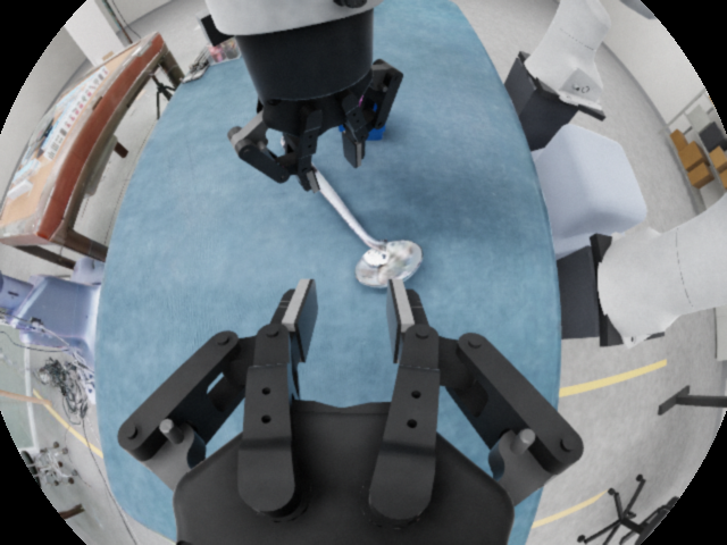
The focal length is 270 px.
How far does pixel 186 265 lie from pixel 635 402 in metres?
2.131

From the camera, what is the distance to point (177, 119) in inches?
14.98

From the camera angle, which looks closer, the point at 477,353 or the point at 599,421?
the point at 477,353

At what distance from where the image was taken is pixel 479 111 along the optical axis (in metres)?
0.367

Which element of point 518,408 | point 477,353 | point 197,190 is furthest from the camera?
point 197,190

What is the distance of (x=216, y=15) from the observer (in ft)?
0.210

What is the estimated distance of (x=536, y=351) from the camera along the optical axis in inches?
10.87

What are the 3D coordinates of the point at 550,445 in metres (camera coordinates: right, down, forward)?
(0.049, 0.045, 0.048)

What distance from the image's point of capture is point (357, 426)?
6.1cm

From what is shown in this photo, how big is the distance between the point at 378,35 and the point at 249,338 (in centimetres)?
65.1

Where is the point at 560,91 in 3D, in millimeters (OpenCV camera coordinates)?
(426, -392, 373)

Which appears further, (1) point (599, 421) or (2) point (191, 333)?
(1) point (599, 421)

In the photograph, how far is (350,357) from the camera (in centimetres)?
28.0

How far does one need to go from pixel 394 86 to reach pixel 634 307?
38.7cm

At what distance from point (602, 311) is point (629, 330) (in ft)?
0.183

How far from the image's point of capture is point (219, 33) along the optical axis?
10.6 centimetres

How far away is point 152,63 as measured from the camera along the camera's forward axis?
0.625 m
